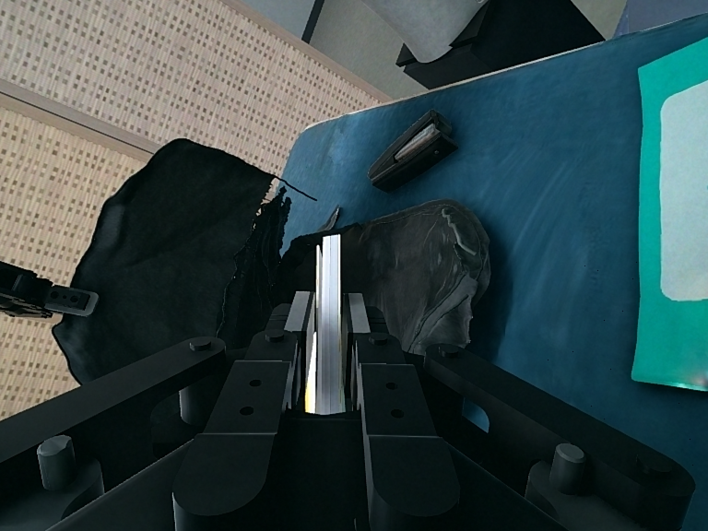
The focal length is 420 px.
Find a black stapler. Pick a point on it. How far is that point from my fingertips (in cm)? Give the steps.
Where the fingertips would meet: at (328, 324), depth ≈ 15.2 cm
Black stapler: at (401, 157), depth ≈ 50.5 cm
Forward = object depth − fingertip depth = 50.5 − 15.2 = 35.3 cm
Right of the fingertips ≈ 6.6 cm
Down from the fingertips ≈ -15.3 cm
Straight-line distance = √(forward² + right² + down²) = √(35.3² + 6.6² + (-15.3)²) = 39.0 cm
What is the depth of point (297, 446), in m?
0.075
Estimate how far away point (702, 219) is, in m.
0.230
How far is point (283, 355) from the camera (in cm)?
10.4
